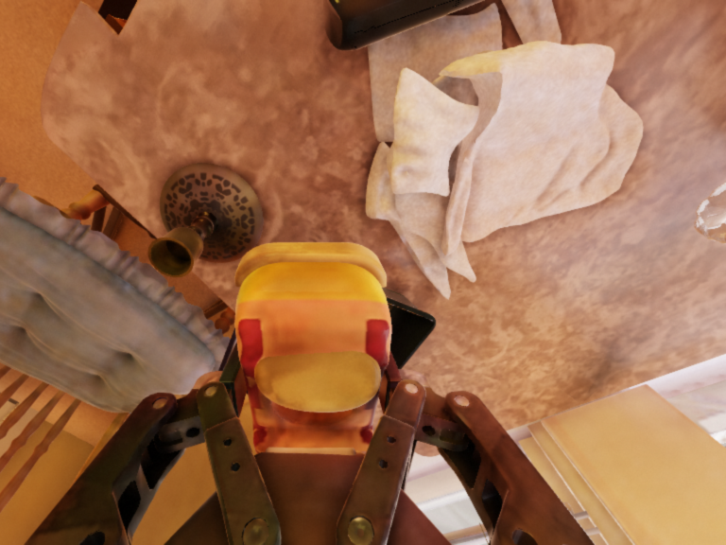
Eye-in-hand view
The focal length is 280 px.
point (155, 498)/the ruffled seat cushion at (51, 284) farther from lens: Point (155, 498).
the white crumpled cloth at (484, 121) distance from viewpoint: 18.3 cm.
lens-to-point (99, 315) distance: 35.6 cm.
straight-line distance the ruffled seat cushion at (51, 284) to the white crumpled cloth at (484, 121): 54.6 cm.
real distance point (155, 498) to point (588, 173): 136.7 cm.
